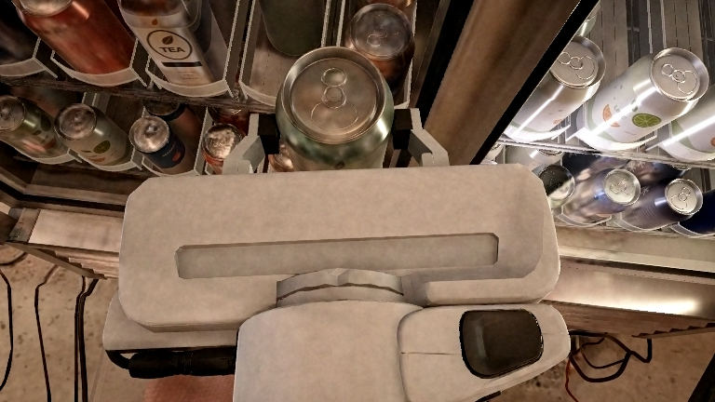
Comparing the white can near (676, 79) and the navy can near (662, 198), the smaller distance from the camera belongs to the white can.
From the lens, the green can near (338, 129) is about 22.6 cm away.
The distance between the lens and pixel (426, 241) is 20.0 cm.
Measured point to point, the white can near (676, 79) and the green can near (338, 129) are 35.2 cm apart.
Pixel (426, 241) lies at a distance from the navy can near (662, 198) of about 59.8 cm.
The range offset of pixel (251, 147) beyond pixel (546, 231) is 4.1 cm.
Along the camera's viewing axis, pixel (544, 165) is 64.6 cm out.
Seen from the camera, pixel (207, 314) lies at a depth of 18.1 cm.
